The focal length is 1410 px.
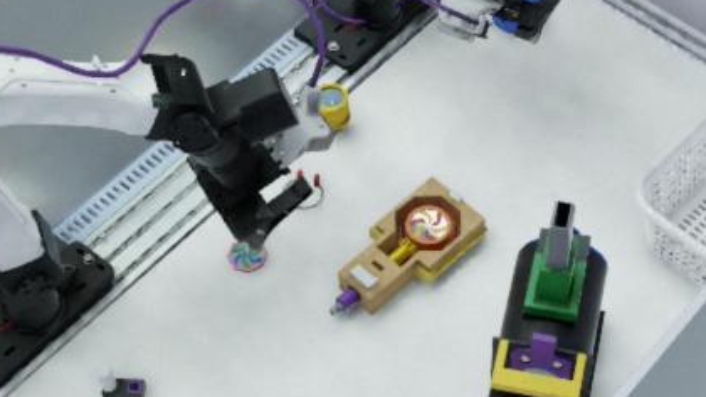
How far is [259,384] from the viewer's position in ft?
5.45

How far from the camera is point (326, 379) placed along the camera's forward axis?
1.66 metres

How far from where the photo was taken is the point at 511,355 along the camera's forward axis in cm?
147.8

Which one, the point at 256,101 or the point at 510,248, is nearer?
the point at 256,101

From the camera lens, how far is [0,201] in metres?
1.50

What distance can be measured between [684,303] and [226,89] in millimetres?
613

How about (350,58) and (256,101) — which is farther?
(350,58)

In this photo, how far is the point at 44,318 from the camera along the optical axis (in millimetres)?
1675

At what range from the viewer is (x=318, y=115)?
5.323ft

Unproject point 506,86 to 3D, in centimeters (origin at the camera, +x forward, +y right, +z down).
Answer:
(189.6, 20.7, -15.1)

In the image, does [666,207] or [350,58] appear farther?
[350,58]

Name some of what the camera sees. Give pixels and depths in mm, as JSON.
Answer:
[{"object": "sleeve", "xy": [558, 288], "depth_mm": 1447}]

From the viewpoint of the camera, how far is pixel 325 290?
1730 mm

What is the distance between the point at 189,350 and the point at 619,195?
1.874 feet

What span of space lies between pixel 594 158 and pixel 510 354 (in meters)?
0.43

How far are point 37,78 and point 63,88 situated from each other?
2.4 cm

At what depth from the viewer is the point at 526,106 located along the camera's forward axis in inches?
73.79

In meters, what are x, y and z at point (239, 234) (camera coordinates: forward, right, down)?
(1.607, -0.126, 0.041)
